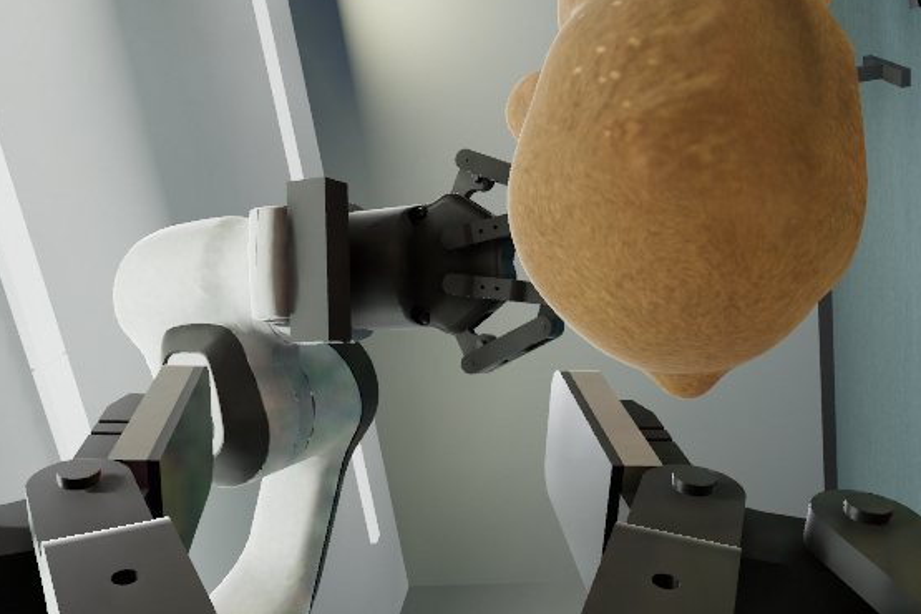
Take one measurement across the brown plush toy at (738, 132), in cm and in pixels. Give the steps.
Actual size ≈ 12.5 cm
Opposite edges: (514, 136), (862, 130)
Size in the image = √((862 - 514)² + (136 - 130)²) = 348 px
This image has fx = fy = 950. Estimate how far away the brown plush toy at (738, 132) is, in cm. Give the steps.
Depth = focal length · actual size / size in the image = 950 · 12.5 / 348 = 34.1 cm
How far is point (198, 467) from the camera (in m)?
0.146
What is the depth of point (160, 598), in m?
0.082
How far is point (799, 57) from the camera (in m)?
0.340
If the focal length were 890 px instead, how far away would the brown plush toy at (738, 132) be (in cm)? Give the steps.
Depth = focal length · actual size / size in the image = 890 · 12.5 / 348 = 32.0 cm
